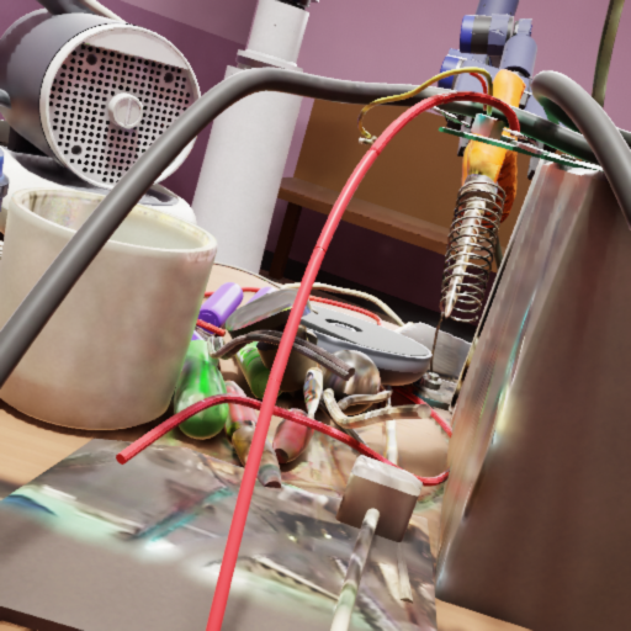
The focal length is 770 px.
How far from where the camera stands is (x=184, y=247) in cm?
33.0

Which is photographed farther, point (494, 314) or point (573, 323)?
point (494, 314)

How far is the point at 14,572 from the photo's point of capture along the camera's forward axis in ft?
0.661

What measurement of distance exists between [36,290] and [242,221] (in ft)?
4.500

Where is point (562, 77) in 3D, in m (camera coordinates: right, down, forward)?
(0.078, -0.076, 0.245)

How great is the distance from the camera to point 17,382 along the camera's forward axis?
0.928 feet

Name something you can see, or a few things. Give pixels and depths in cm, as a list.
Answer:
- white-topped connector (377, 481): 26.6 cm
- beige wire (378, 413): 27.2 cm
- green circuit board (494, 126): 28.3 cm
- black wire (350, 369): 25.1 cm

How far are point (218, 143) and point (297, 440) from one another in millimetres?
1292

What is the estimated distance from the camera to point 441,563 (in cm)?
25.8

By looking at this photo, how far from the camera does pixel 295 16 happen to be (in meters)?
1.480

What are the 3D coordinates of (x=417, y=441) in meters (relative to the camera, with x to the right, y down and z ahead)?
(0.049, 0.061, 0.372)

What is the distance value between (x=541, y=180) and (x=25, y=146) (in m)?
0.398

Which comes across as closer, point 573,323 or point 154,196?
point 573,323

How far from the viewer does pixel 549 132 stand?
11.32 inches

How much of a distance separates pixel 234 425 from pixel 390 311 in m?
0.327

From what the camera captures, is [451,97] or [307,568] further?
[451,97]

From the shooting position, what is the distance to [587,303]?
0.224m

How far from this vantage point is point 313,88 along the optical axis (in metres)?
0.278
